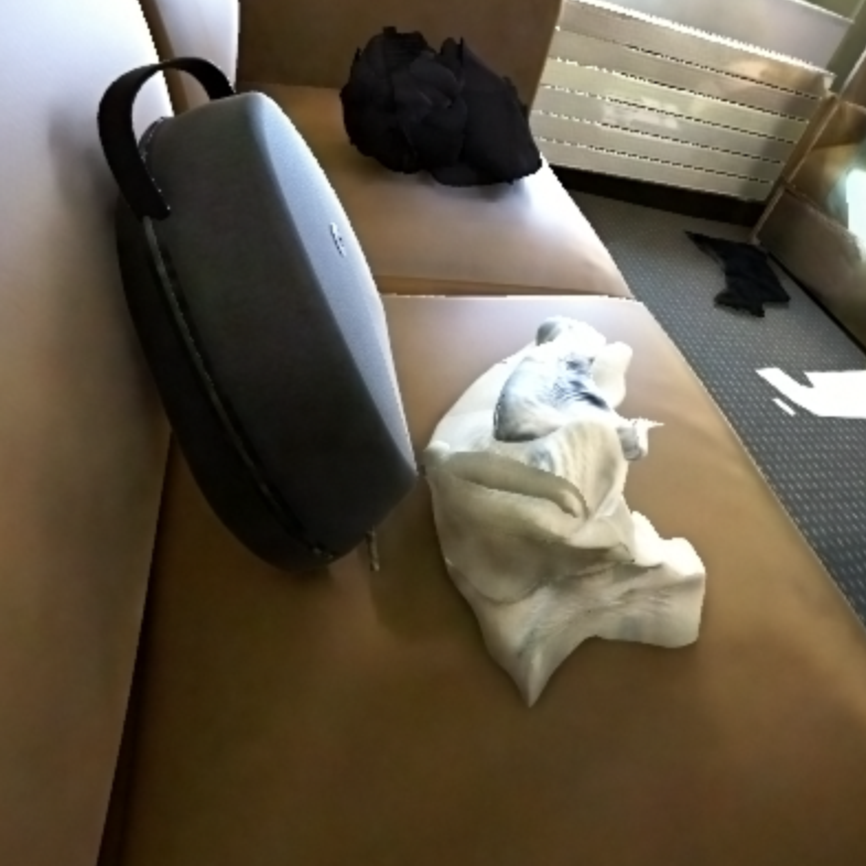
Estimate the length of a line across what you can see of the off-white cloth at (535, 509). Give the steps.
Actual span ~ 20.1 cm
Opposite edges: (464, 392), (614, 638)
Span in the image = sqrt((614 - 464)**2 + (638 - 392)**2) = 288 px
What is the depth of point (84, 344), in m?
0.21
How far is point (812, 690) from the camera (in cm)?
38.4
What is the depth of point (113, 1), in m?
0.34
